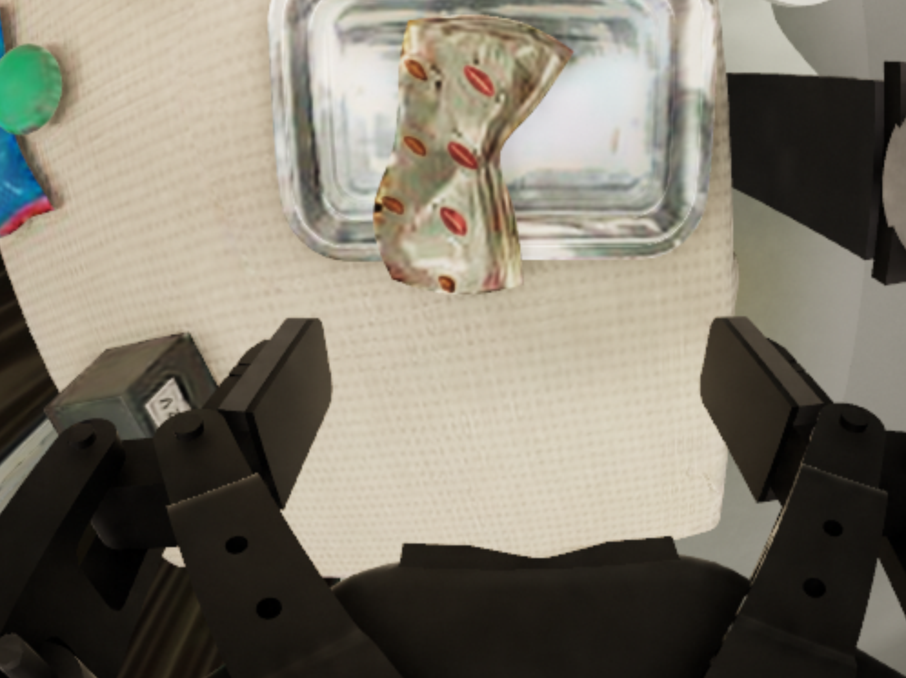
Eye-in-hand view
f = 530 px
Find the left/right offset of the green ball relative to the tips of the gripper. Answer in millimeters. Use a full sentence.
Relative to the jaws, the side-to-side position of the green ball is 331 millimeters to the left.
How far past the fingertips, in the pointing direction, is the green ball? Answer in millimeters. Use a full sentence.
The along-axis distance from the fingertips to the green ball works out to 175 millimeters.
